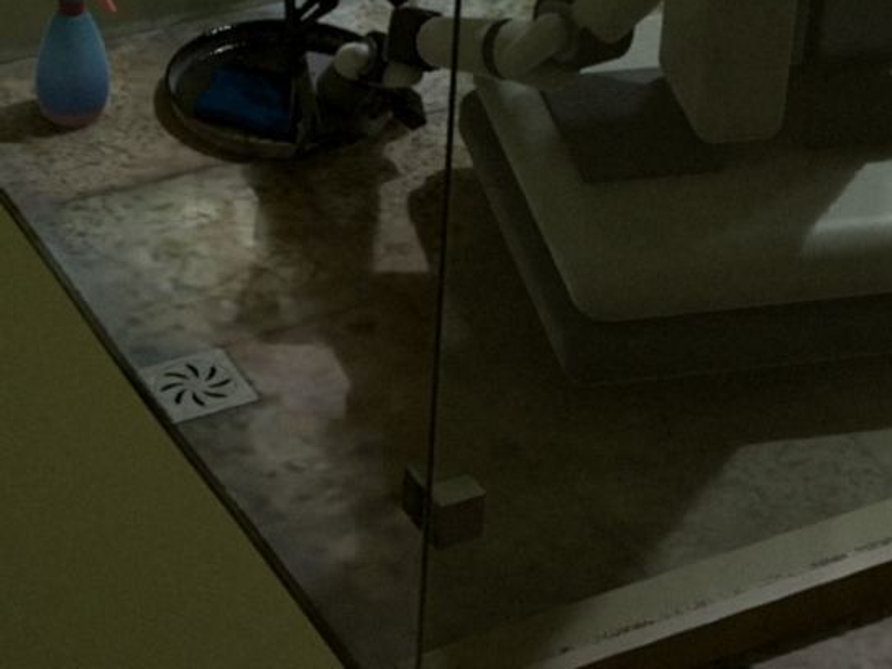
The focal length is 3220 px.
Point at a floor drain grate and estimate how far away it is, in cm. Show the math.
Pixel: (193, 395)
Edge pixels: (151, 398), (239, 373)
Apparent span = √((239 - 151)² + (398 - 373)²) = 91 px
True span ≈ 9.7 cm
Depth = focal length × true span / apparent span = 3220 × 9.7 / 91 = 343.2 cm
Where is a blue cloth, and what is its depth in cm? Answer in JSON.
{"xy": [242, 101], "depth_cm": 366.2}
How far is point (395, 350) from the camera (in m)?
3.304
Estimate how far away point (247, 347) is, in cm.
330.2
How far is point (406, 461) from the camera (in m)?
3.151
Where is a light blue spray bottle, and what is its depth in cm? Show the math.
Pixel: (68, 96)
Edge pixels: (36, 67), (108, 67)
Apparent span = 108 - 36 = 72 px
True span ≈ 7.9 cm
Depth = focal length × true span / apparent span = 3220 × 7.9 / 72 = 353.3 cm
